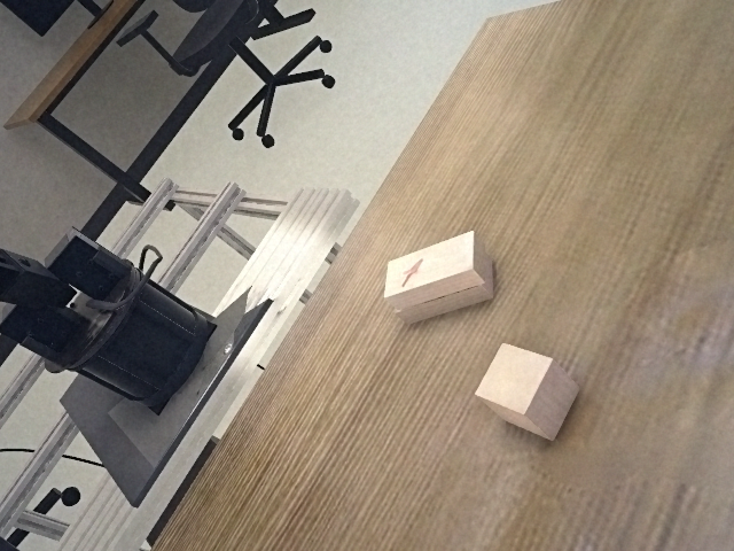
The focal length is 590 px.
Depth reading at the spot at pixel (718, 70)? A rough figure will do. -> About 34 centimetres
Depth reading at the spot at pixel (583, 5)? A rough figure will do. -> About 46 centimetres
Depth reading at the flat wooden block at (431, 305)? A rough figure will do. -> About 36 centimetres
Depth reading at the spot at pixel (387, 187)? A rough figure will do. -> About 48 centimetres
Depth reading at the spot at pixel (635, 100)? A rough figure will do. -> About 37 centimetres
